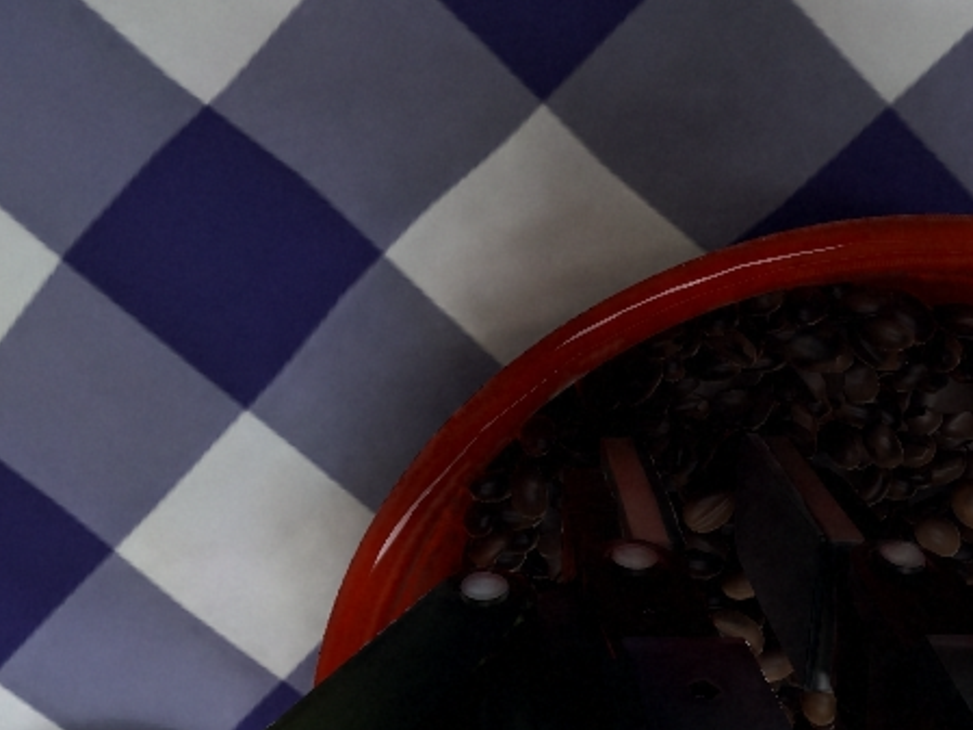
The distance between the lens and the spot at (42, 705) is 0.209 metres.
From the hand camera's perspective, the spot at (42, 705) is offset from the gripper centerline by 0.062 metres down.
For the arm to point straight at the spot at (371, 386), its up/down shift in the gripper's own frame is 0.007 metres up.
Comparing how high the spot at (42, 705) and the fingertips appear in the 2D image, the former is lower.
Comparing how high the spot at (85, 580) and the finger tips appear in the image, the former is lower.
